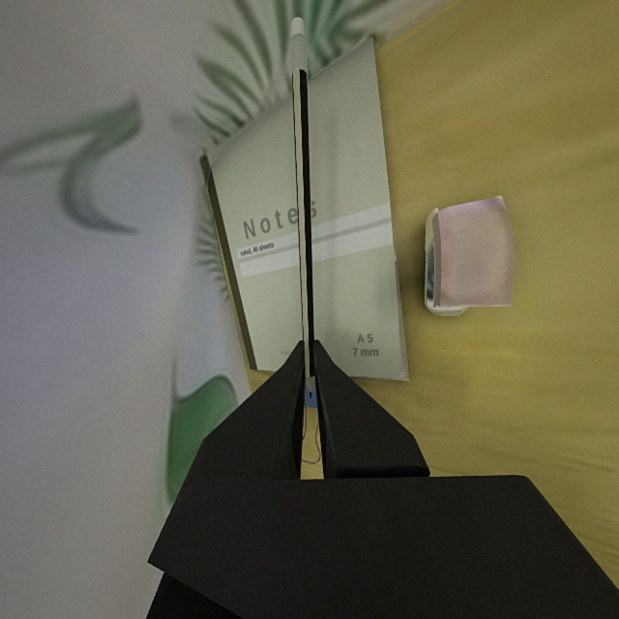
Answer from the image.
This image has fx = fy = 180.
1. Kindly provide the distance between the black pencil at (304, 229) and the pink mini stapler at (467, 271).
A. 0.037 m
B. 0.076 m
C. 0.018 m
B
2. Which is the far one, the black pencil at (304, 229) or the pink mini stapler at (467, 271)?
A. the pink mini stapler
B. the black pencil
B
3. The point at (396, 178) — depth?
A. 0.116 m
B. 0.225 m
A
4. Identify whichever of the point at (446, 105) and the point at (446, 461) lies farther from the camera.
A. the point at (446, 105)
B. the point at (446, 461)
B
5. Depth of the point at (327, 389) from the viewer?
A. 0.060 m
B. 0.091 m
C. 0.138 m
A
6. Camera distance of the point at (447, 302)?
A. 0.079 m
B. 0.111 m
A
7. Estimate depth: the point at (546, 387).
A. 0.105 m
B. 0.012 m
C. 0.051 m
D. 0.025 m
A
8. Along the viewing direction, how far away is the point at (518, 255)?
A. 0.054 m
B. 0.029 m
C. 0.100 m
D. 0.185 m
C
